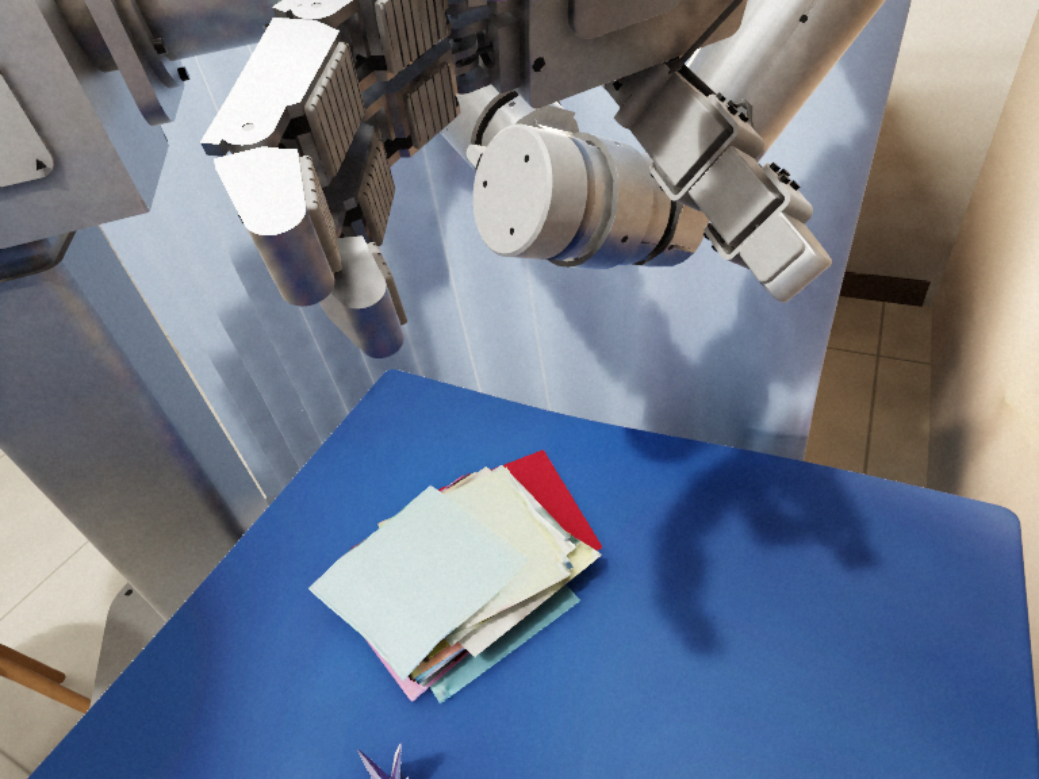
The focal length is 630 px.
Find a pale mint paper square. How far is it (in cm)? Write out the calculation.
Position in the image: (420, 580)
Endpoints: (360, 634), (474, 519)
Span in pixels = √((474 - 360)² + (634 - 519)²) = 162 px
Actual span ≈ 13.9 cm
Distance = focal length · actual span / span in pixels = 630 · 13.9 / 162 = 54.1 cm
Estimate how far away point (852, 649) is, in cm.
50.1
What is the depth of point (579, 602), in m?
0.561
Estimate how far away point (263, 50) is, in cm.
16.0
